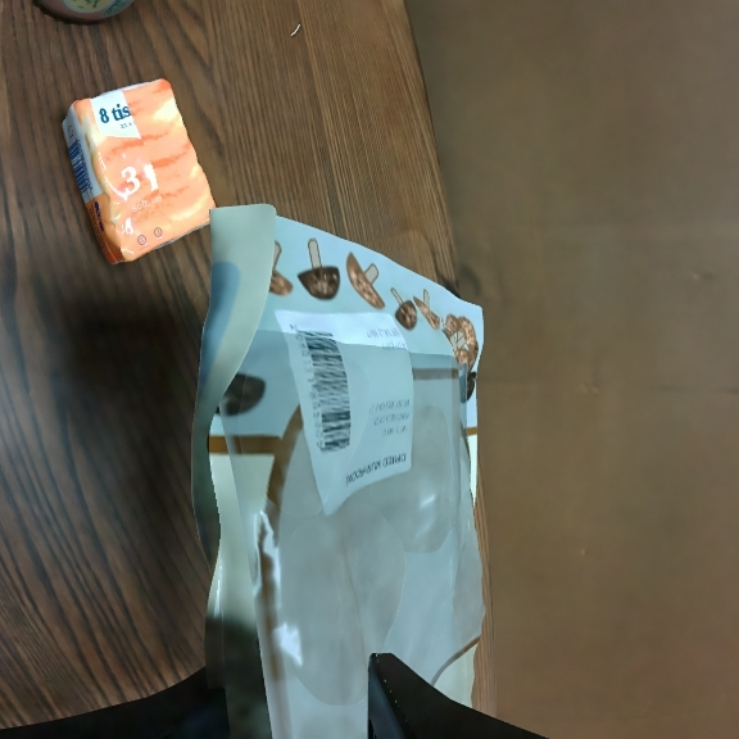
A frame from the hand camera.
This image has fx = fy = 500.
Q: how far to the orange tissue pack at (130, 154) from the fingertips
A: 19.9 centimeters
